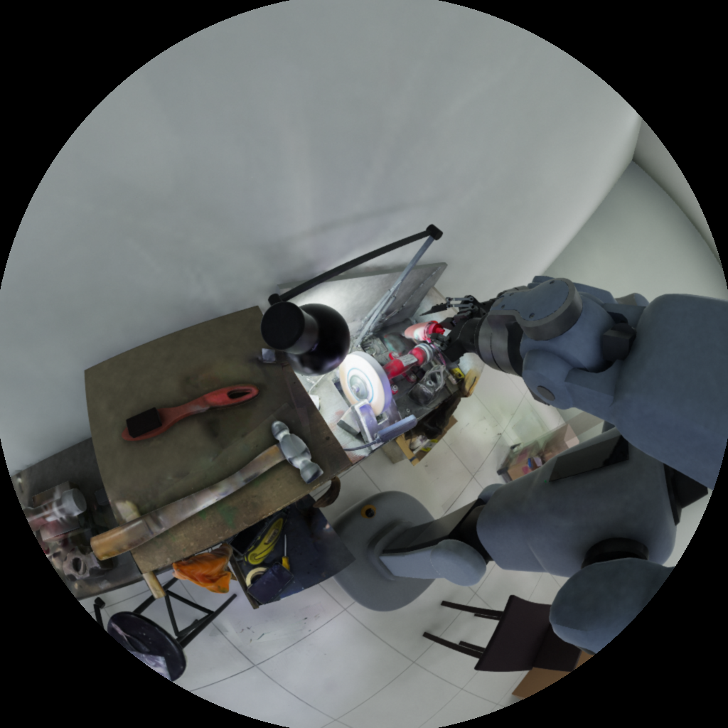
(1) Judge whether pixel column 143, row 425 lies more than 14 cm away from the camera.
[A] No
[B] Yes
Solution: B
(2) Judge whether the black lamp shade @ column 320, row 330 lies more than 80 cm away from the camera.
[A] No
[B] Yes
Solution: A
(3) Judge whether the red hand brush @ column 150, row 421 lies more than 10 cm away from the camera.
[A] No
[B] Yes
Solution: B
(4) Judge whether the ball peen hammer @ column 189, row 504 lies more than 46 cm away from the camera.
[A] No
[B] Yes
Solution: A
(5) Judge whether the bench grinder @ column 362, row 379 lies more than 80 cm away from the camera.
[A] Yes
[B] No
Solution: B
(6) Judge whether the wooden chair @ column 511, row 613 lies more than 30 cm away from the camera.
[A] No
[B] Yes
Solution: B
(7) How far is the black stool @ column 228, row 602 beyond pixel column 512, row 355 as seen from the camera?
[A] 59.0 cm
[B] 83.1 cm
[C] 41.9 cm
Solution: C
